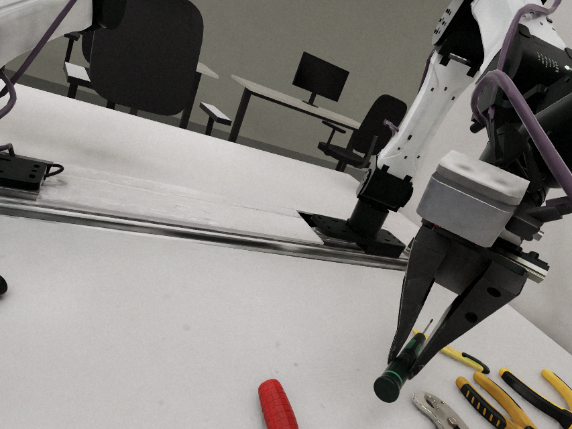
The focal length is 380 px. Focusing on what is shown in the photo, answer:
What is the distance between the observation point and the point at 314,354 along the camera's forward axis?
0.387m

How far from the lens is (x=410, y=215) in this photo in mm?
1008

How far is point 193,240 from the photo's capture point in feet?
1.790

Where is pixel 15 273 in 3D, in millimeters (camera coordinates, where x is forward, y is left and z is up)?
(347, 239, -53)

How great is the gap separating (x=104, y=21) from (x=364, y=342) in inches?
22.59

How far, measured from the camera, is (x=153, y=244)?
0.469 meters

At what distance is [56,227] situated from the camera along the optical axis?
431 mm

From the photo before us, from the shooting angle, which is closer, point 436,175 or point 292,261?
point 436,175

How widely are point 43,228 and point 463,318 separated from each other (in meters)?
0.419

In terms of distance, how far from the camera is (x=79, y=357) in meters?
0.293

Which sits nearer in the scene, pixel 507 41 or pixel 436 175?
pixel 436 175

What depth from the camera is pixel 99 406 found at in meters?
0.263

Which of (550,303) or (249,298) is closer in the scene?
(249,298)

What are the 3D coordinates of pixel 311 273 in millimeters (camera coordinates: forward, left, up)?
(544, -37, -86)

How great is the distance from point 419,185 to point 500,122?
0.707 metres

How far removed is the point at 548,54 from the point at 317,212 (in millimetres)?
518

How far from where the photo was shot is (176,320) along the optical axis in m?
0.364
